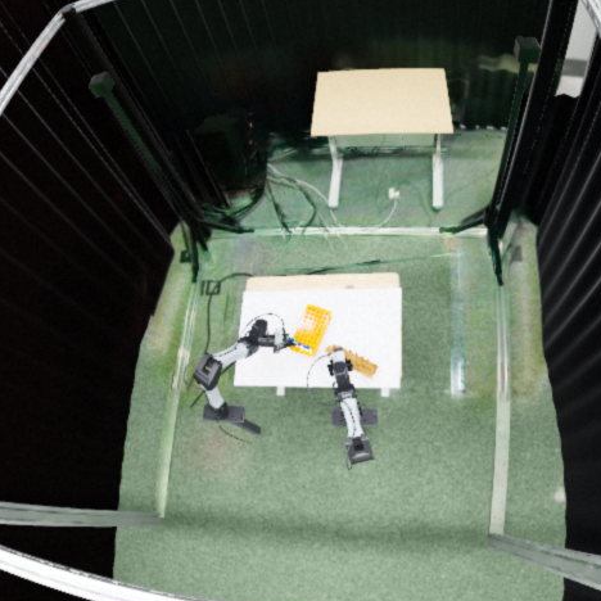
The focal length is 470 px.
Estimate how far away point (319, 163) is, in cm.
333.4
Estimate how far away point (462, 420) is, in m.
2.572
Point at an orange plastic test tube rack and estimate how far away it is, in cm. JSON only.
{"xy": [312, 324], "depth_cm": 224.1}
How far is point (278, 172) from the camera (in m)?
3.357
